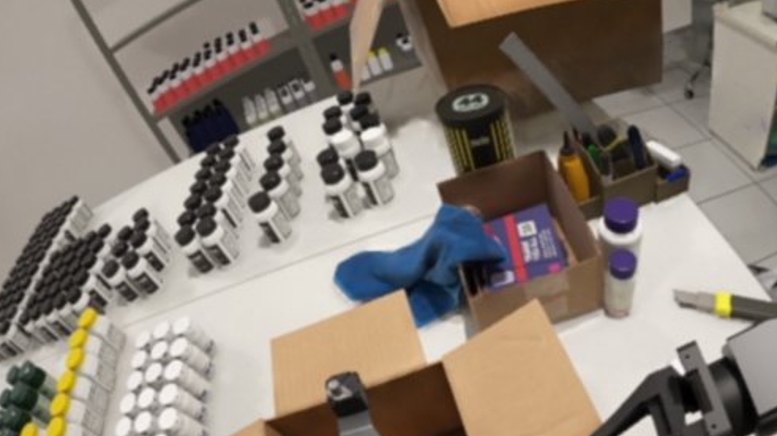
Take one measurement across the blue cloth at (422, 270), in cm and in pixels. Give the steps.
Real size: about 11.5 cm
Edges: (407, 243), (446, 313)
Apparent size = sqrt((446 - 407)^2 + (313 - 243)^2) = 80 px
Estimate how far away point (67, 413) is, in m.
0.591
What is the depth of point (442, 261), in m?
0.568
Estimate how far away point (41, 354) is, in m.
0.876
